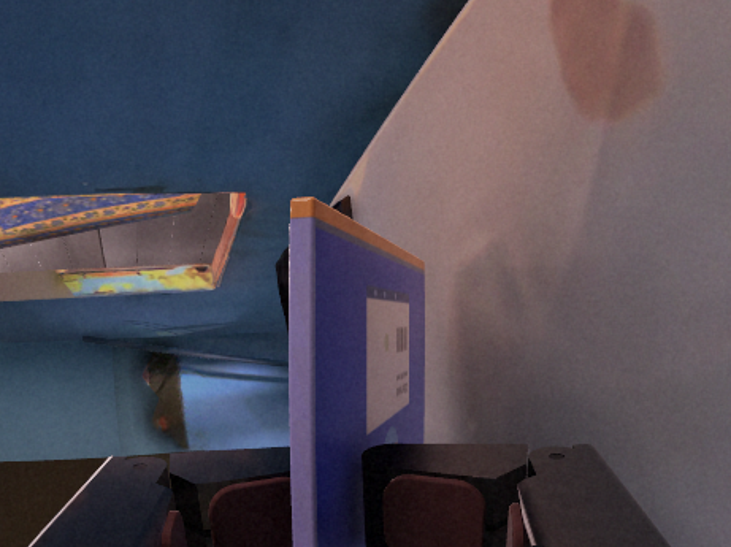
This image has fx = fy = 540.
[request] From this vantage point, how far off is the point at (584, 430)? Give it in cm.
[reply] 21.2
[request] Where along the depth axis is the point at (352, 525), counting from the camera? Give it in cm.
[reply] 15.9
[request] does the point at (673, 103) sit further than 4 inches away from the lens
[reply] Yep
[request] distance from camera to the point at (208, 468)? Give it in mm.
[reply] 153
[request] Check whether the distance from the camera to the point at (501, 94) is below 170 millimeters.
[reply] Nope
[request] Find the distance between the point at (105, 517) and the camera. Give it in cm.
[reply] 11.3
